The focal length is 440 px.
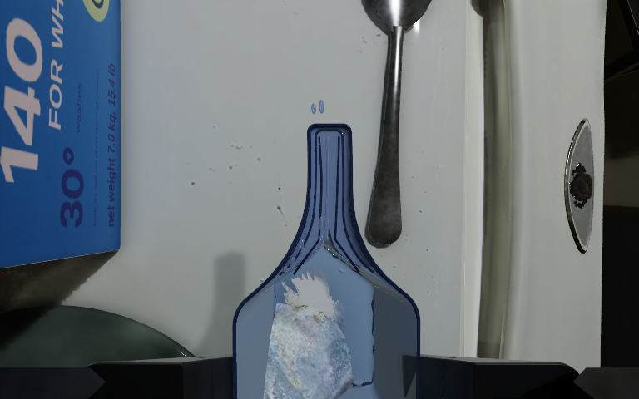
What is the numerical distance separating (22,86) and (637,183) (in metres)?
1.369

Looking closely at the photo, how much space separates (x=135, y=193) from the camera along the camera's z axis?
253 millimetres

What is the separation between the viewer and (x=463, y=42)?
0.267 meters

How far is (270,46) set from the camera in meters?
0.256

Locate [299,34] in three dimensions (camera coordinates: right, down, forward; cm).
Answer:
(-1.2, -9.6, 25.6)

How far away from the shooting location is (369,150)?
255mm

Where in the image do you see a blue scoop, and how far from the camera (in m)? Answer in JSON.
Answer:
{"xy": [354, 317], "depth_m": 0.220}

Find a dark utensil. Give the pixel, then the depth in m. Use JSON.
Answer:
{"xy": [389, 224], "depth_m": 0.250}

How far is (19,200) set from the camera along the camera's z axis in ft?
0.545

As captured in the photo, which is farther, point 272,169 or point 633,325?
point 633,325

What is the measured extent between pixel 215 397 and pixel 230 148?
0.489 ft

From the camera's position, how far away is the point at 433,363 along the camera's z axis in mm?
142

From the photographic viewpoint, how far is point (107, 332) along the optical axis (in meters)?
0.243

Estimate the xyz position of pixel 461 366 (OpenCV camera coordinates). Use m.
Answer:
(0.039, 0.046, 0.122)

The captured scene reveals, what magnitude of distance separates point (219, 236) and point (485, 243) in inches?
7.02

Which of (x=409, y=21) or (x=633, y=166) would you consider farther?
(x=633, y=166)

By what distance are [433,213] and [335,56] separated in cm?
10.8

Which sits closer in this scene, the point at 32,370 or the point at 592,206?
the point at 32,370

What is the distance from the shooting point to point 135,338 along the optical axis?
9.61 inches
